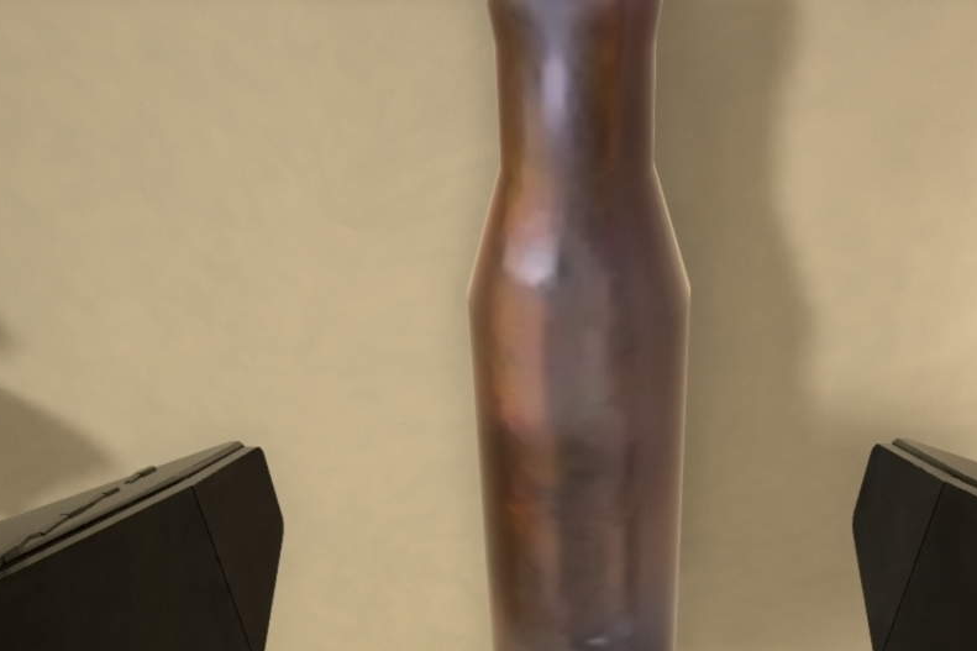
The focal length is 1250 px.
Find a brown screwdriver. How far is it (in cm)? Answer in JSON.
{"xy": [584, 285], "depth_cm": 10.5}
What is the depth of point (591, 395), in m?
0.110
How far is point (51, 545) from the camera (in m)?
0.065
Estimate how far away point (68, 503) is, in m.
0.075
